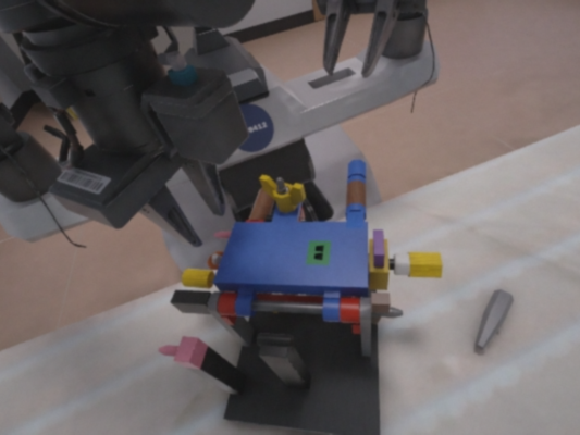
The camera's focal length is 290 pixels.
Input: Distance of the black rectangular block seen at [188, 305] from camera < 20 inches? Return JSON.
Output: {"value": true}
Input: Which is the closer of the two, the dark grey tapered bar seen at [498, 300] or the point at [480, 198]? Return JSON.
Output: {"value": "dark grey tapered bar seen at [498, 300]"}
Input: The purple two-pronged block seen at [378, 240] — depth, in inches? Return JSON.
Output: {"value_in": 8.7}
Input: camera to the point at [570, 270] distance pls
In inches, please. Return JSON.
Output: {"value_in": 11.7}
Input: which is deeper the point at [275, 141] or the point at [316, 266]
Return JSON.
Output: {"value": "point at [275, 141]"}
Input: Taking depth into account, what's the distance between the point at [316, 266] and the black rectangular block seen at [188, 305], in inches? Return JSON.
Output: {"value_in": 4.3}
